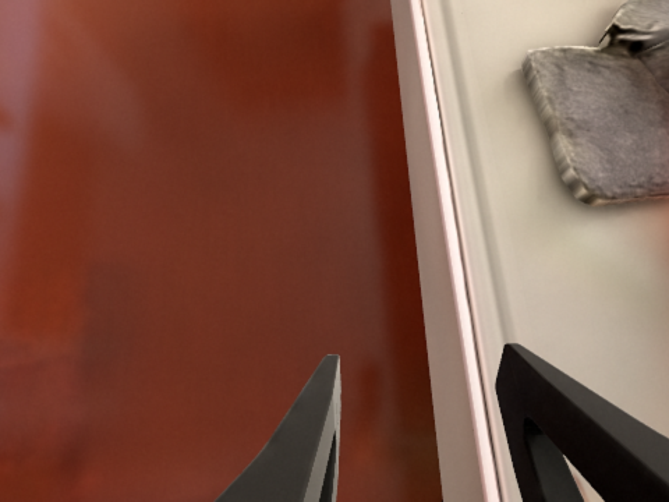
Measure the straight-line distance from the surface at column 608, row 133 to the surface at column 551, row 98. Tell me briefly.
~5.2 centimeters
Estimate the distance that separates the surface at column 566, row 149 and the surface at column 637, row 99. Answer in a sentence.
I'd say 7.8 centimeters.
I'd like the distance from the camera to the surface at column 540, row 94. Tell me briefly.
Maybe 29.0 centimeters.
